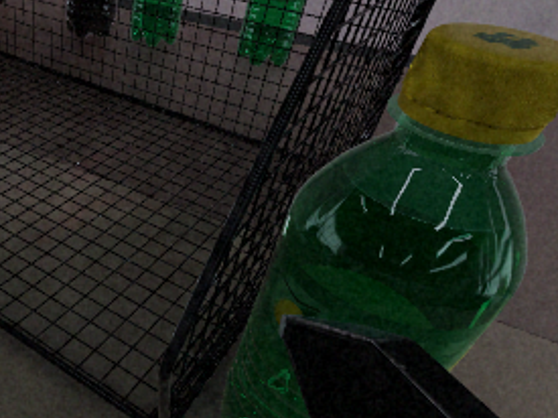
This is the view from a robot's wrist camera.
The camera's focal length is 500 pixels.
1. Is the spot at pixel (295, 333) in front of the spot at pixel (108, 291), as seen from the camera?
Yes
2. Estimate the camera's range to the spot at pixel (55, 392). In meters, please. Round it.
0.19
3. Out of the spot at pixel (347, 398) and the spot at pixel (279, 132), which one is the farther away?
spot at pixel (279, 132)
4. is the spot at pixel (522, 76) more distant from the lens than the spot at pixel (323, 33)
No
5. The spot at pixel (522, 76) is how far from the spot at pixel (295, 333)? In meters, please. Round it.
0.07
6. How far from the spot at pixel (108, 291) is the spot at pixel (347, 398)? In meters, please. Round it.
0.19
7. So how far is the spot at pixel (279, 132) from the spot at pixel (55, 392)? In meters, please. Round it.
0.14
